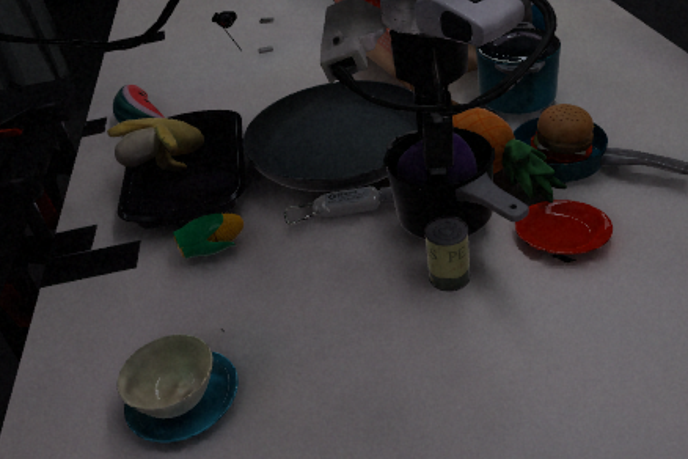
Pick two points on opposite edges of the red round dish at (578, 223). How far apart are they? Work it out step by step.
Real span ~ 9.9 cm
Edges: (515, 227), (612, 227)
Span in pixels = 612 - 515 = 97 px
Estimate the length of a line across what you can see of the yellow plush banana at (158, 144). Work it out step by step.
Real span ~ 11.4 cm
Edges: (116, 144), (202, 144)
Span in pixels = 202 - 116 = 86 px
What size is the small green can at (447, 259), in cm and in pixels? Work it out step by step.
Real span ~ 7.5 cm
Edges: (445, 215), (449, 290)
Span in pixels = sqrt((449 - 445)**2 + (290 - 215)**2) = 75 px
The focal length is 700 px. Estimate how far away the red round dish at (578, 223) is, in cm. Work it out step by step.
Distance from the camera = focal length * real span / span in pixels = 700 * 9.9 / 97 = 71.4 cm
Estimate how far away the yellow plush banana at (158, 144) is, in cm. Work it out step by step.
Distance from the camera = focal length * real span / span in pixels = 700 * 11.4 / 86 = 92.8 cm
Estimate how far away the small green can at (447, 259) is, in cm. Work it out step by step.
Distance from the camera = focal length * real span / span in pixels = 700 * 7.5 / 75 = 70.0 cm
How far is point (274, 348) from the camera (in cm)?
66.3
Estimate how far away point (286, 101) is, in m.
1.004
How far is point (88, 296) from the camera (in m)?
0.755
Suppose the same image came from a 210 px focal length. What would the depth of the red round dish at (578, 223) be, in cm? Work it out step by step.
Distance from the camera = focal length * real span / span in pixels = 210 * 9.9 / 97 = 21.4 cm
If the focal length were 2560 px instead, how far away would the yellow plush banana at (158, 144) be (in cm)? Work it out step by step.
Distance from the camera = focal length * real span / span in pixels = 2560 * 11.4 / 86 = 339.3 cm
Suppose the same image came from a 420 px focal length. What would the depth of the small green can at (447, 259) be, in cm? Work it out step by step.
Distance from the camera = focal length * real span / span in pixels = 420 * 7.5 / 75 = 42.0 cm
